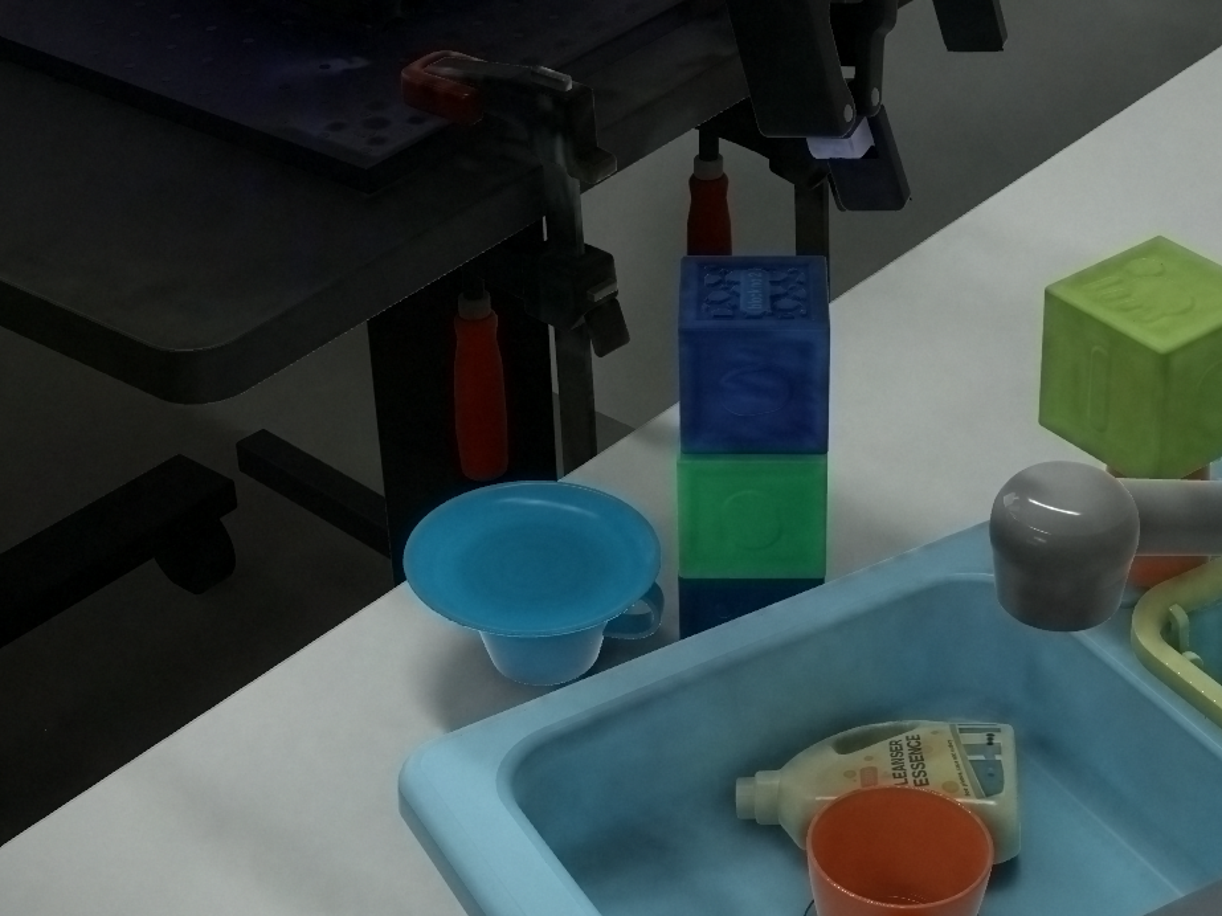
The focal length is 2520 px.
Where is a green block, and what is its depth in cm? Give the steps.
Location: (739, 514)
Edges: (676, 501), (827, 501)
Apparent size = 827 − 676 = 151 px
Actual size ≈ 5.5 cm
Depth = focal length × actual size ÷ apparent size = 2520 × 5.5 ÷ 151 = 91.8 cm
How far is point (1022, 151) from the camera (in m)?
1.876
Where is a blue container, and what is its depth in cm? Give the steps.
Location: (551, 552)
Edges: (404, 558), (661, 558)
Apparent size = 661 − 404 = 257 px
Actual size ≈ 9.8 cm
Depth = focal length × actual size ÷ apparent size = 2520 × 9.8 ÷ 257 = 96.1 cm
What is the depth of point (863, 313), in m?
1.204
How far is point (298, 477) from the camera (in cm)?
208.3
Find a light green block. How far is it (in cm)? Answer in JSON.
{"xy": [1135, 324], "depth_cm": 78.8}
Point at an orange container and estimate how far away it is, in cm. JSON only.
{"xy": [887, 872], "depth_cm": 81.8}
